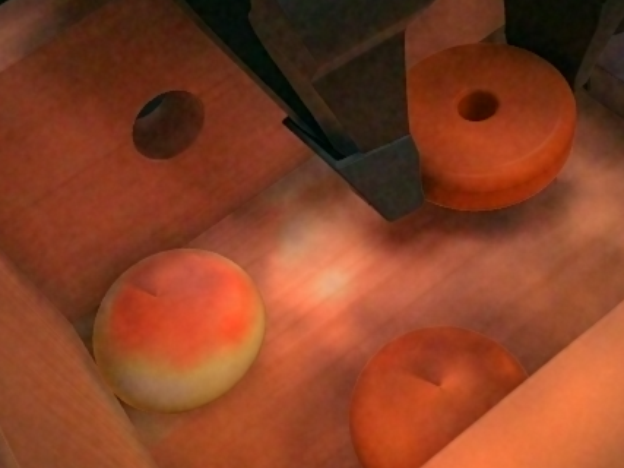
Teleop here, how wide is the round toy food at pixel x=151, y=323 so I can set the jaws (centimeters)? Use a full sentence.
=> For the round toy food at pixel x=151, y=323, the width is 3.6 centimetres.
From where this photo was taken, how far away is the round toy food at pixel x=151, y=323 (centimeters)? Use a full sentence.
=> Relative to the camera, the round toy food at pixel x=151, y=323 sits at a depth of 14.7 centimetres.
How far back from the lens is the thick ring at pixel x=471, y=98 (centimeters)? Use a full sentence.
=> Measured from the camera, the thick ring at pixel x=471, y=98 is 14.7 centimetres away.
